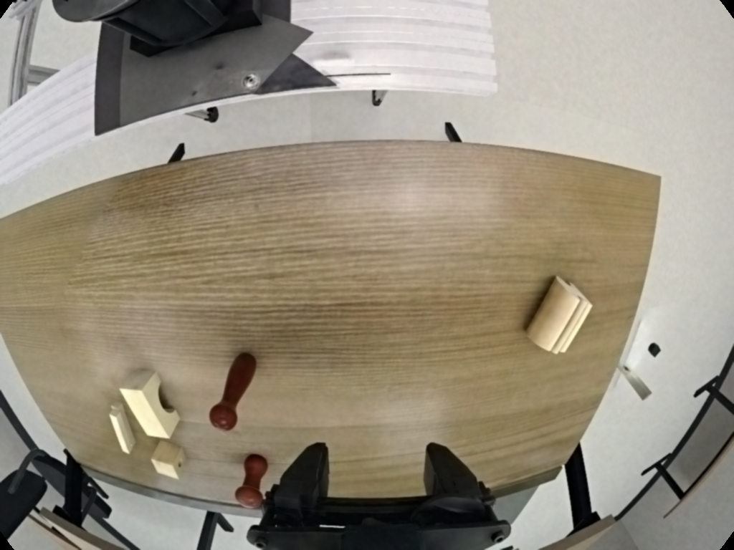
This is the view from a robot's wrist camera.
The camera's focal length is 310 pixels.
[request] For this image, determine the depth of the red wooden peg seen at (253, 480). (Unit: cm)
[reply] It's roughly 24 centimeters from the lens.
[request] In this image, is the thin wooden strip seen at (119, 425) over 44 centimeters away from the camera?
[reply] No.
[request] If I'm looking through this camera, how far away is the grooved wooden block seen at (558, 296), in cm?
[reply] Somewhere near 20 centimeters.
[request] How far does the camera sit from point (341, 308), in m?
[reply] Point (341, 308) sits about 0.21 meters away.
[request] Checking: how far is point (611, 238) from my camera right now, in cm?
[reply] Around 21 centimeters.
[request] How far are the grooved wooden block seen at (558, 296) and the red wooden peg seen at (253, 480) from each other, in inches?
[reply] approx 12 inches
